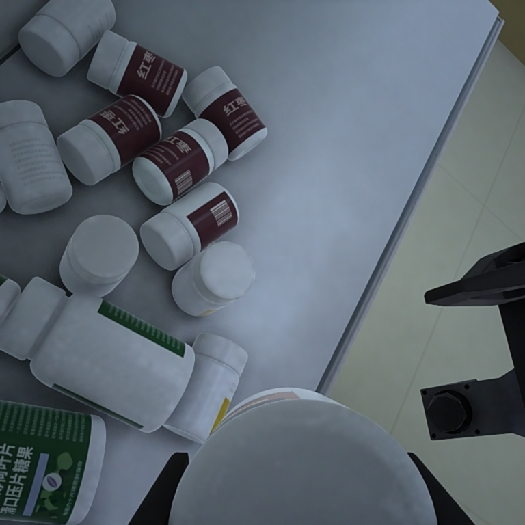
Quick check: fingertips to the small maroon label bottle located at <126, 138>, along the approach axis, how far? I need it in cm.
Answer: Roughly 22.0 centimetres.
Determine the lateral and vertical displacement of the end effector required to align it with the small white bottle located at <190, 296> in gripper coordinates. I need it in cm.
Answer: Left 4.7 centimetres, down 7.0 centimetres.
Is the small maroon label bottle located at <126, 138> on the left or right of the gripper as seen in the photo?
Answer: Left.
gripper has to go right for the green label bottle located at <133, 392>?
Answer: No.
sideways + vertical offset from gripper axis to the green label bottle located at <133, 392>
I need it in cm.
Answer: Left 6.8 centimetres, down 8.5 centimetres.
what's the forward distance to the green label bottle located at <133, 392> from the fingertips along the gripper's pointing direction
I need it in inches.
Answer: Roughly 4.3 inches.
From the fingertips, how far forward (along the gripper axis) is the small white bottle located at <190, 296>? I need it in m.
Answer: Roughly 0.169 metres.
